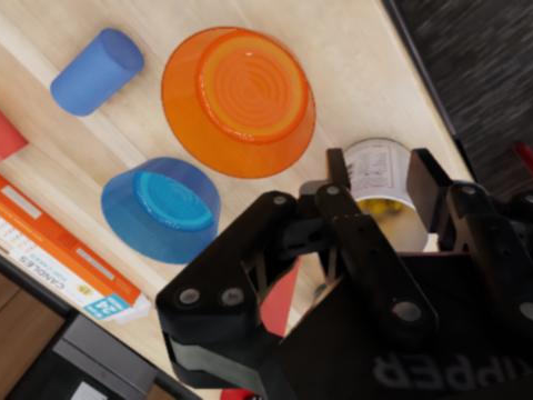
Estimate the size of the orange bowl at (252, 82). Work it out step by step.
Physical size ≈ 12.1 cm
Endpoints: (162, 102), (315, 102)
Size in the image = 315 - 162 = 153 px
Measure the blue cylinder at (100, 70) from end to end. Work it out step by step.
Physical size ≈ 8.3 cm
Endpoints: (63, 108), (131, 40)
Size in the image = sqrt((131 - 63)^2 + (108 - 40)^2) = 96 px
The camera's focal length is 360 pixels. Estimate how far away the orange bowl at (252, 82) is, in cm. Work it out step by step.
Depth = focal length * physical size / size in the image = 360 * 12.1 / 153 = 28.5 cm
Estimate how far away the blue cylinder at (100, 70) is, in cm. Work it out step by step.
Depth = focal length * physical size / size in the image = 360 * 8.3 / 96 = 31.1 cm
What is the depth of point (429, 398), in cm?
6.4
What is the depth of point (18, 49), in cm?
32.7
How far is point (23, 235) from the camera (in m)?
0.442
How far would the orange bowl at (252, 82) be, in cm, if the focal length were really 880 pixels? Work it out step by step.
Depth = focal length * physical size / size in the image = 880 * 12.1 / 153 = 69.6 cm
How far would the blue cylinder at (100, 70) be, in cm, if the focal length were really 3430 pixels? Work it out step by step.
Depth = focal length * physical size / size in the image = 3430 * 8.3 / 96 = 296.6 cm
